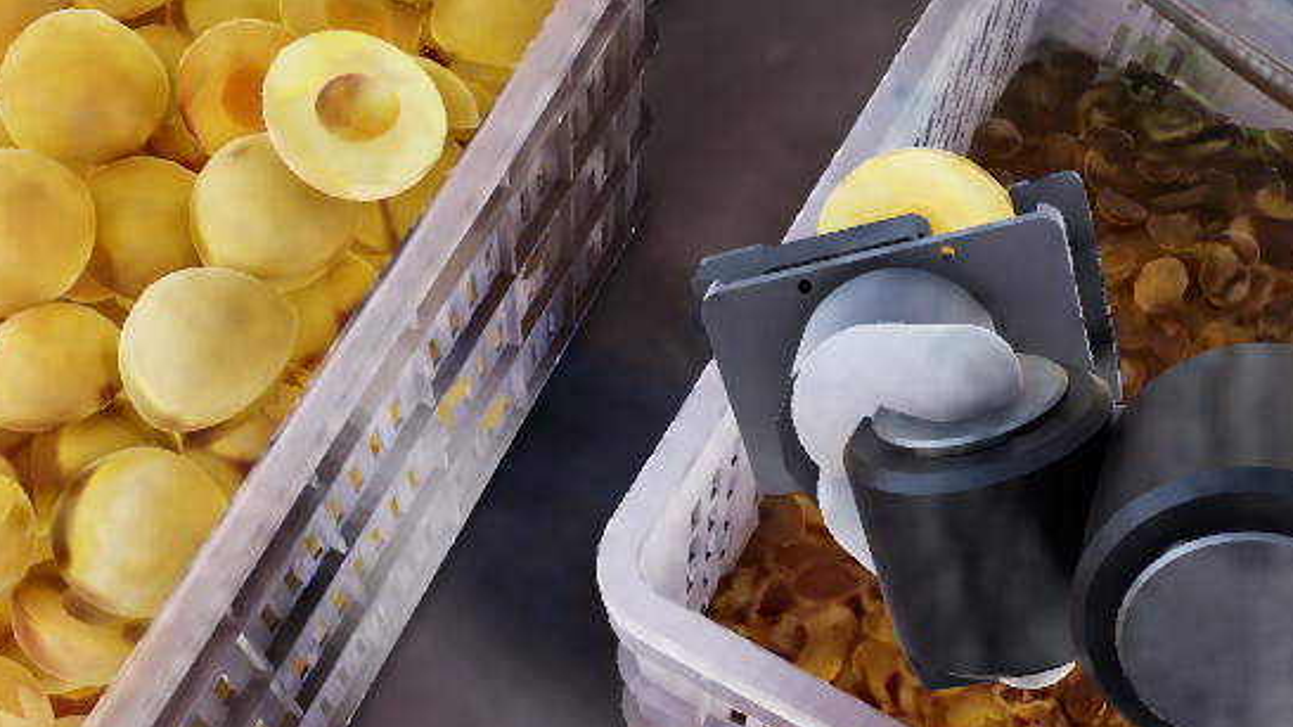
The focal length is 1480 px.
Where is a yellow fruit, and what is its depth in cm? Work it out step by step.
Pixel: (387, 103)
Endpoints: (285, 47), (419, 181)
Apparent span = √((419 − 285)² + (181 − 47)²) = 190 px
Real span ≈ 7.2 cm
Distance = focal length × real span / apparent span = 1480 × 7.2 / 190 = 56.1 cm
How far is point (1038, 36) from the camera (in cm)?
91.0
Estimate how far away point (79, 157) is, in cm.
60.5
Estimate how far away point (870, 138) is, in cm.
62.7
